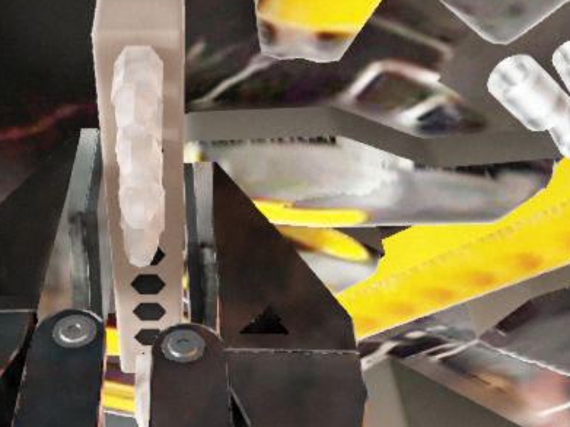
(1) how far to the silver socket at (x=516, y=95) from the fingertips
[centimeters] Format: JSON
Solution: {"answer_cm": 10}
